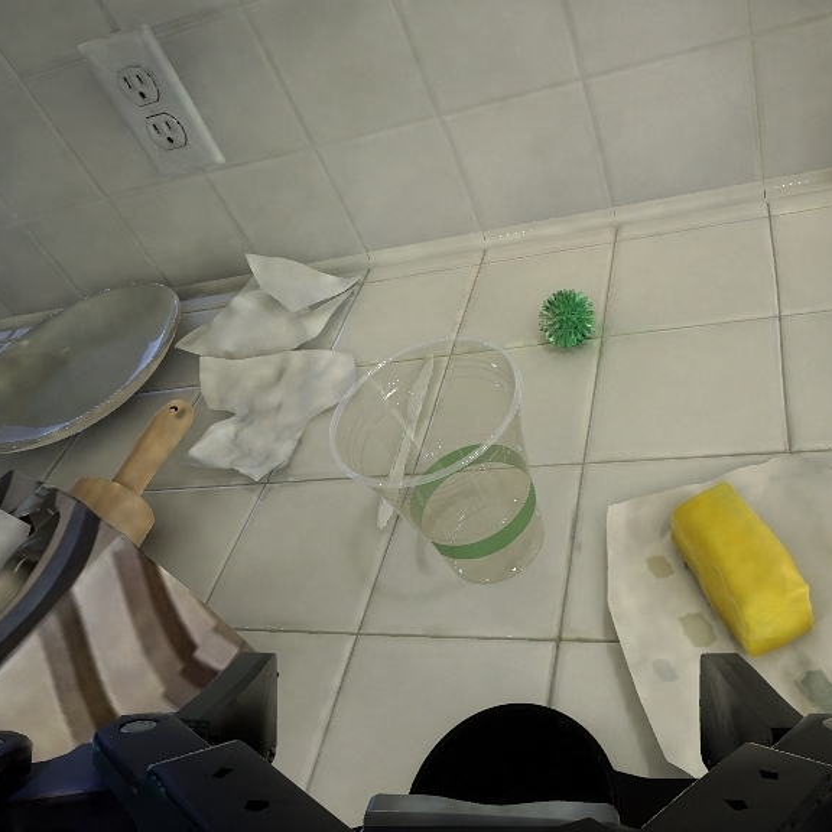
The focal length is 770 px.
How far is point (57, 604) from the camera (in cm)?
30.3
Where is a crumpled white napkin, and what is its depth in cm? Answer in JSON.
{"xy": [270, 436], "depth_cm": 54.7}
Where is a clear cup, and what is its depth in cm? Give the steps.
Position in the image: (461, 415)
Edges: (374, 365), (542, 518)
Apparent span = √((542 - 374)² + (518 - 365)²) = 227 px
True span ≈ 11.7 cm
Depth = focal length · true span / apparent span = 770 · 11.7 / 227 = 39.7 cm
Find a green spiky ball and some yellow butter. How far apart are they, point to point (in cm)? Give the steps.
Green spiky ball: at (565, 308), depth ≈ 50.1 cm
Yellow butter: at (727, 565), depth ≈ 33.0 cm
Offset across the image ≈ 14.4 cm
Depth offset = 50.1 - 33.0 = 17.1 cm
Total distance = √(offset across the image² + depth offset²) = √(14.4² + 17.1²) = 22.4 cm
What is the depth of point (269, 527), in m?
0.490
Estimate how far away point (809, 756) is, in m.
0.099
